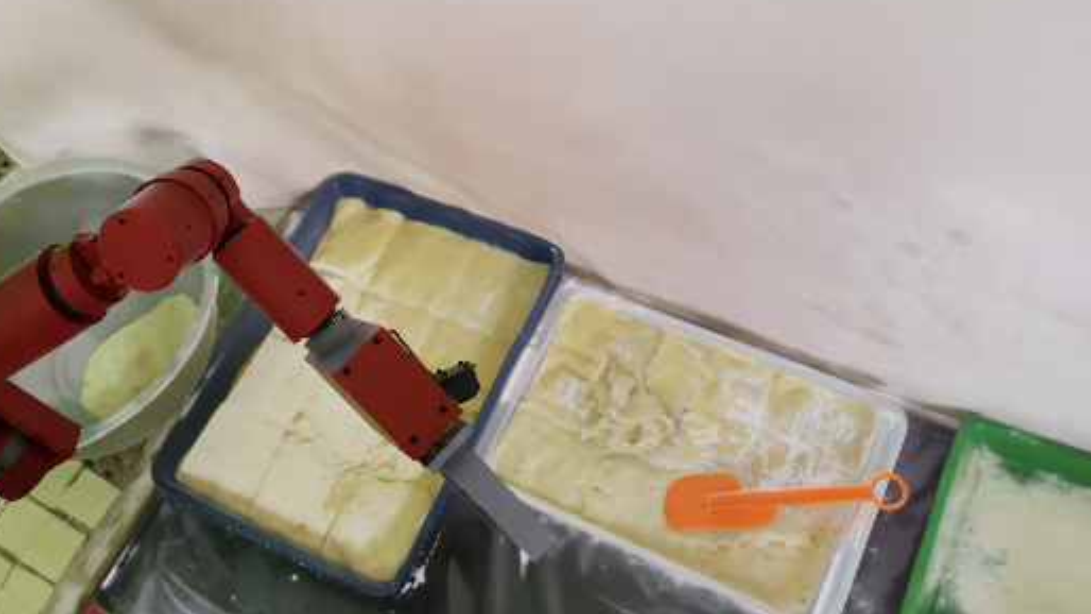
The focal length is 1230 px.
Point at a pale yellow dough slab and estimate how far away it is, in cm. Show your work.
Pixel: (546, 453)
Edges: (526, 393), (846, 516)
Span in pixels = √((846 - 526)² + (516 - 393)²) = 343 px
Real span ≈ 27.3 cm
Depth = focal length × real span / span in pixels = 1230 × 27.3 / 343 = 97.9 cm
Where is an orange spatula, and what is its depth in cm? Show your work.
Pixel: (684, 498)
Edges: (664, 502), (908, 500)
Span in pixels = √((908 - 664)² + (502 - 500)²) = 244 px
Real span ≈ 18.3 cm
Depth = focal length × real span / span in pixels = 1230 × 18.3 / 244 = 92.2 cm
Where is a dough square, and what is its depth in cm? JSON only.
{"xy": [92, 496], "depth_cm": 108.7}
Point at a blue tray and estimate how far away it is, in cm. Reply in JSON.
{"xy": [194, 421], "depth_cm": 108.5}
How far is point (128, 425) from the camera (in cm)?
103.5
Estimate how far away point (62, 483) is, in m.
1.10
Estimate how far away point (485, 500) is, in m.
0.78
